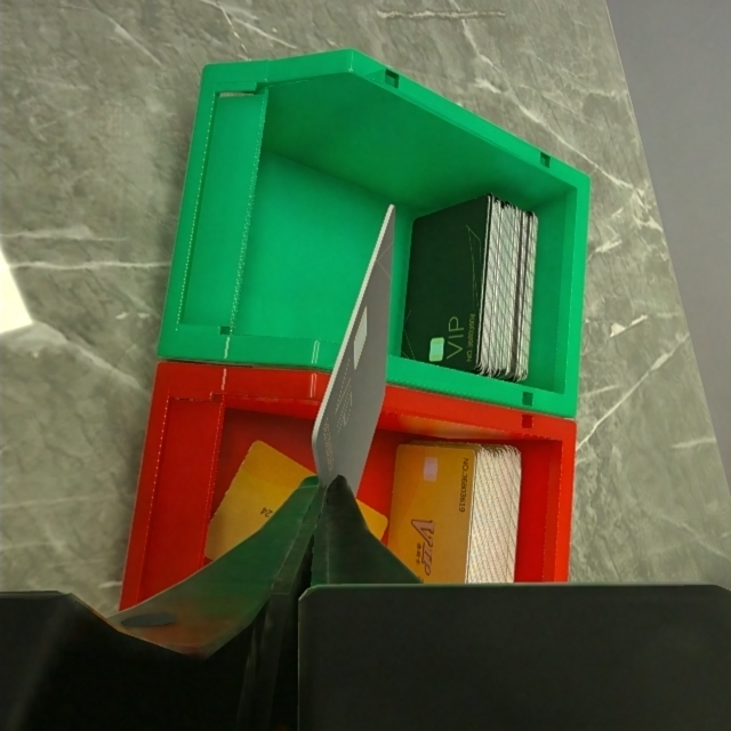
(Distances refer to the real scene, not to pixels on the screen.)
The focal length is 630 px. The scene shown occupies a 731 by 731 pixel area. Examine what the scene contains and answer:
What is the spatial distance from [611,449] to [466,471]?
0.635ft

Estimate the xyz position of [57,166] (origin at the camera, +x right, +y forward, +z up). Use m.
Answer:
(-0.121, 0.245, 0.078)

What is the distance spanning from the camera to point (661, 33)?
44.1cm

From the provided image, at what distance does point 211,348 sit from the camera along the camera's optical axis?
228 mm

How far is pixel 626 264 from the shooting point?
0.457 metres

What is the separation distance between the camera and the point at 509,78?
0.398 meters

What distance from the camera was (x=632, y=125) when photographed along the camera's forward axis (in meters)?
0.472

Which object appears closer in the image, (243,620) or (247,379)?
(243,620)

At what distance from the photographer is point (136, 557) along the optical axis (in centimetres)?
22.2

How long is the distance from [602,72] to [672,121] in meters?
0.062

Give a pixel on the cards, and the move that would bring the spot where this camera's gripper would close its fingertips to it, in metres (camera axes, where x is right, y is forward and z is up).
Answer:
(504, 528), offset (0.073, 0.161, -0.053)

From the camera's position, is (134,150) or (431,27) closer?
(134,150)

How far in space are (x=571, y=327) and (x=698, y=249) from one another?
0.813 ft

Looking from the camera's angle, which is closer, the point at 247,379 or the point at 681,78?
the point at 247,379

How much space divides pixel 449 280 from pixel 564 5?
0.853ft

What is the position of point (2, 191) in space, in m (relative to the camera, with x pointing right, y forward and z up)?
(-0.136, 0.234, 0.065)

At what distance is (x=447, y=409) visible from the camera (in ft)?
0.806

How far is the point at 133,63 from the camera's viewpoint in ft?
0.867
